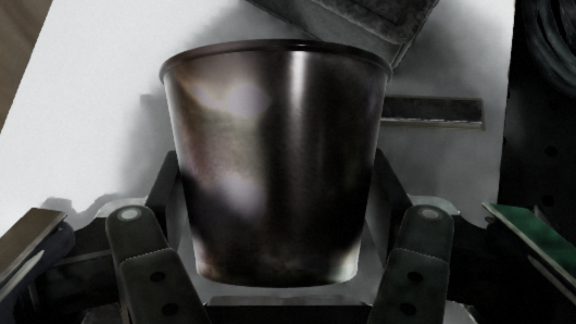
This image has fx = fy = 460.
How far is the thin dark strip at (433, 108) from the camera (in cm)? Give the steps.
Actual size ≈ 1.4 cm
Opposite edges: (432, 129), (434, 95)
Size in the image = √((434 - 432)² + (129 - 95)²) = 34 px
Distance = focal length · actual size / size in the image = 460 · 1.4 / 34 = 18.9 cm
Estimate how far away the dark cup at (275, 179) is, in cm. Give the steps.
Actual size ≈ 6.2 cm
Opposite edges: (275, 39), (275, 287)
Size in the image = 287 - 39 = 248 px
Distance = focal length · actual size / size in the image = 460 · 6.2 / 248 = 11.5 cm
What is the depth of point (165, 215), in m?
0.12
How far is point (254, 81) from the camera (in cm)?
11.5
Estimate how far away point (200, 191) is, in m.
0.12
